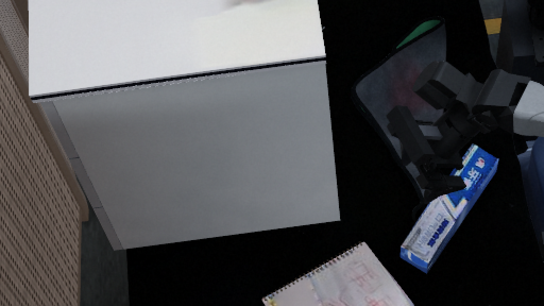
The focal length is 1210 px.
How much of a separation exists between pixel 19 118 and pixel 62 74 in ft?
2.85

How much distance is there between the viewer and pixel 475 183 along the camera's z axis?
2.09m

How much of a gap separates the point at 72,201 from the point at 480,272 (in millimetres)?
1167

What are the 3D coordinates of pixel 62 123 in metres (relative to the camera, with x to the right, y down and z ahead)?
(-0.293, -0.041, 1.691)

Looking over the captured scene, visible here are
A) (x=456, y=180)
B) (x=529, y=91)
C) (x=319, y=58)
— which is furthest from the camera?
(x=456, y=180)

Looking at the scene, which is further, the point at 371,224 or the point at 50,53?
the point at 371,224

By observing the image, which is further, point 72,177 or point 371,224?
point 72,177

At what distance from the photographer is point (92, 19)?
1.66m

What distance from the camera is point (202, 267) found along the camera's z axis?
82.97 inches

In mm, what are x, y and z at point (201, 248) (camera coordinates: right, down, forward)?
(-124, 167, 2125)

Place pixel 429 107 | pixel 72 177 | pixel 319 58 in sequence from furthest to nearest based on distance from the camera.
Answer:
pixel 72 177, pixel 429 107, pixel 319 58

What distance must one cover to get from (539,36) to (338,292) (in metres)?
0.62

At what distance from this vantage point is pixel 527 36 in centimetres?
227.7

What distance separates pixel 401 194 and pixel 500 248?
198 millimetres

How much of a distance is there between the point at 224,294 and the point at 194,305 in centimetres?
5.4

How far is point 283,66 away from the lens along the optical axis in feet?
5.29

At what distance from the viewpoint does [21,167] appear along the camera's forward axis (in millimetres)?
2435

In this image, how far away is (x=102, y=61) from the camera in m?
1.62

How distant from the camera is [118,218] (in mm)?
1960

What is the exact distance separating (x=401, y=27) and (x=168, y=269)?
64.7 cm

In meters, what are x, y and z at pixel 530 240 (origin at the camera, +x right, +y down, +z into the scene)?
(0.443, 0.150, 2.076)

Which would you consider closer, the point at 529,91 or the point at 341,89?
the point at 529,91

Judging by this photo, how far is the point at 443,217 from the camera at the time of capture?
2.07m
